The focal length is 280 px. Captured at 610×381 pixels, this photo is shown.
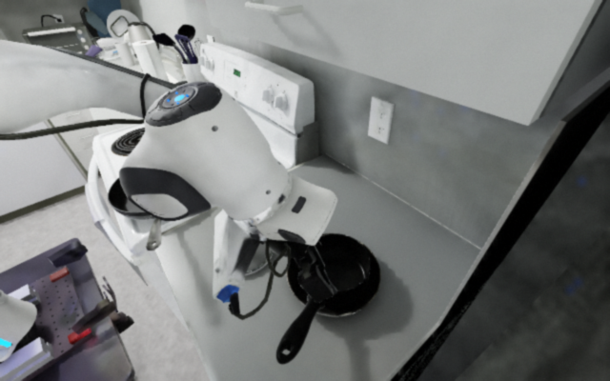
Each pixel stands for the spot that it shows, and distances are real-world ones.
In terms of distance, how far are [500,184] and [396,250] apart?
0.862ft

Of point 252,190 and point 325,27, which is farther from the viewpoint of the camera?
point 325,27

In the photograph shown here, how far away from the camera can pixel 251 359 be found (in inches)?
20.10

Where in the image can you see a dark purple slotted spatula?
(176,37)

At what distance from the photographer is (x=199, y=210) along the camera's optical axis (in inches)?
11.54

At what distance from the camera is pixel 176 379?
50.76 inches

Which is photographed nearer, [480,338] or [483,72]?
[483,72]

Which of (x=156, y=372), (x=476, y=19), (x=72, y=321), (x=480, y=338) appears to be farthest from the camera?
(x=156, y=372)

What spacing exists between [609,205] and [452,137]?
0.885ft

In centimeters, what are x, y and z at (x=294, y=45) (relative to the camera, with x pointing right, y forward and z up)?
(-1.6, 39.2, 20.6)

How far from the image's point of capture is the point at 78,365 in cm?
67.0

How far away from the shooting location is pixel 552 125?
17.87 inches

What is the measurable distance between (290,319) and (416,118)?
53.1 centimetres

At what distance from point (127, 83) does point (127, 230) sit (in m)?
0.569

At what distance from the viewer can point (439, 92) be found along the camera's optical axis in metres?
0.254

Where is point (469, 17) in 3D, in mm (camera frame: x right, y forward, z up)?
(125, 210, 132)

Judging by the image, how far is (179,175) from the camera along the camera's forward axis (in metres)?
0.267

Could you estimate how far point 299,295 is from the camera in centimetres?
58.7
